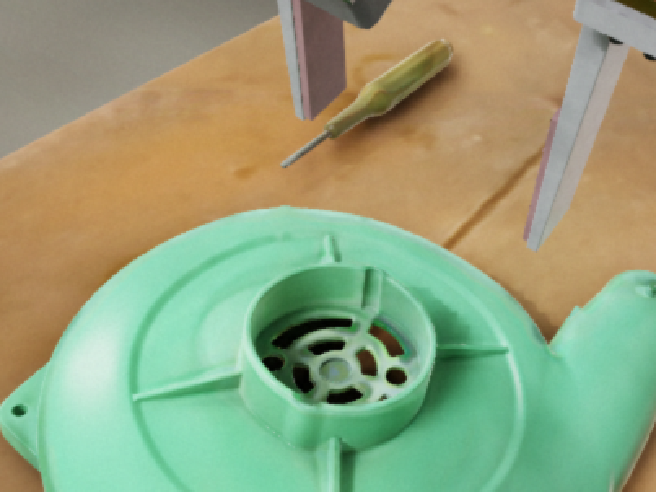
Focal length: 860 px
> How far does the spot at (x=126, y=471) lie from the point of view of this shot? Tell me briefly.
Depth: 9.7 inches.
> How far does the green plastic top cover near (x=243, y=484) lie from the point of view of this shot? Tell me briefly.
Depth: 9.7 inches.
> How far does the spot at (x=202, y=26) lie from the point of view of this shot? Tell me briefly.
Depth: 75.0 inches.
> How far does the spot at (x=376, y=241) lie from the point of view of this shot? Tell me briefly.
Depth: 12.7 inches.
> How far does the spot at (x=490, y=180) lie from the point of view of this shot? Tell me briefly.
Depth: 15.5 inches.
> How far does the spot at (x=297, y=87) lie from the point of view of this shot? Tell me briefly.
Depth: 10.9 inches.
